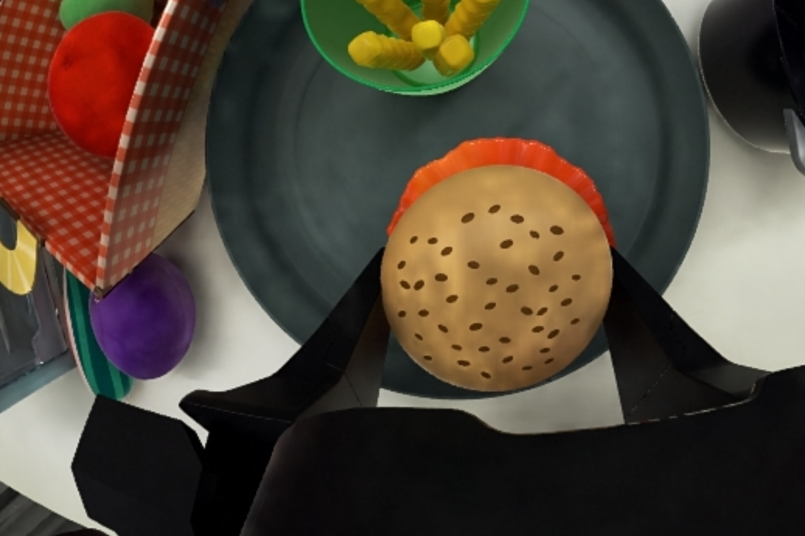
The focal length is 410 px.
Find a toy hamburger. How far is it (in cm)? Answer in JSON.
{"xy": [493, 260], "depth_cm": 9.7}
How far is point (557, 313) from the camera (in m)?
0.098
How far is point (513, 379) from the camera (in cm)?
10.6
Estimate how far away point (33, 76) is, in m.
0.152
